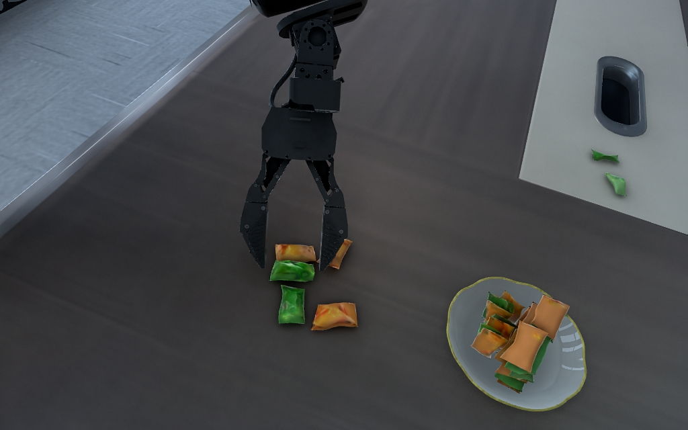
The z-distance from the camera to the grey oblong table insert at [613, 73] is 98.2 cm.
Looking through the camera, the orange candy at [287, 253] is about 58.2 cm away.
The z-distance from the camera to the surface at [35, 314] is 51.3 cm.
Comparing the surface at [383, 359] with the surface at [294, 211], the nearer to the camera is the surface at [383, 359].
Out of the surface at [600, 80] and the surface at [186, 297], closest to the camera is the surface at [186, 297].
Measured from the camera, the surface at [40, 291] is 53.0 cm away.
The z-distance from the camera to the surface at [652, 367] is 54.2 cm.
